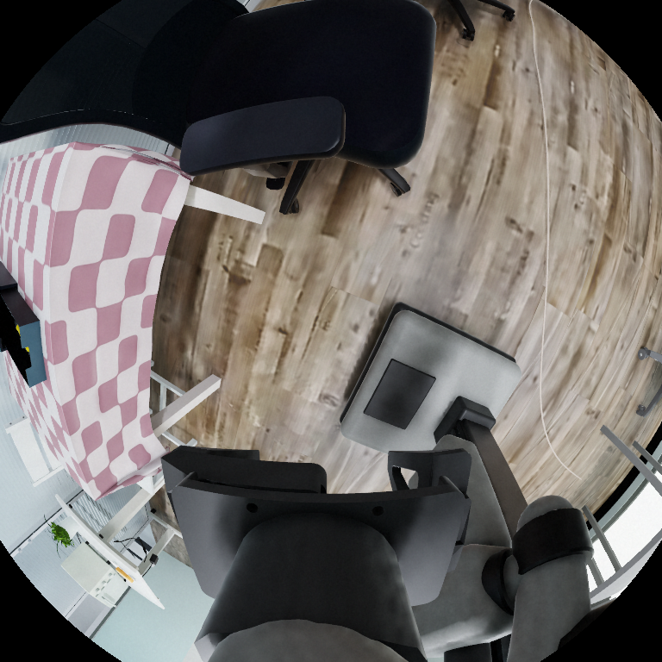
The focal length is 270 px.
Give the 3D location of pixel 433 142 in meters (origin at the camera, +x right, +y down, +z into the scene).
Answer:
(0.360, -0.664, 0.742)

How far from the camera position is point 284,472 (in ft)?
0.298

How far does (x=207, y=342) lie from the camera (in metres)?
1.094

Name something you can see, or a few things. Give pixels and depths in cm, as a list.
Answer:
- white chair (57, 465): 63.7 cm

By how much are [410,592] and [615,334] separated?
1.436 metres

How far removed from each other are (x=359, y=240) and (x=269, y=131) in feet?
2.117

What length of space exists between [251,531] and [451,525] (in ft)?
0.224

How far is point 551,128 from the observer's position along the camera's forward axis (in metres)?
0.603

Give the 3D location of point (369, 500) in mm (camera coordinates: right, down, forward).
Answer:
(12, 53, 72)

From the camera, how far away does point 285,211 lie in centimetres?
81.2

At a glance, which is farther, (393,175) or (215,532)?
(393,175)

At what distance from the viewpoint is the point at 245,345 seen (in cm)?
105.9

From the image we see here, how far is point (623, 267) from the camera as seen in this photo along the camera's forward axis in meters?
0.661

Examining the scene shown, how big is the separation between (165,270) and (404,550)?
1.306 meters

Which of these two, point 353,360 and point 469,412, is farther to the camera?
point 353,360

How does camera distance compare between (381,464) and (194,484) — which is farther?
(381,464)

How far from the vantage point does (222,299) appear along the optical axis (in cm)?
103.0

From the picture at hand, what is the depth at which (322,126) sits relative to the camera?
0.252 meters
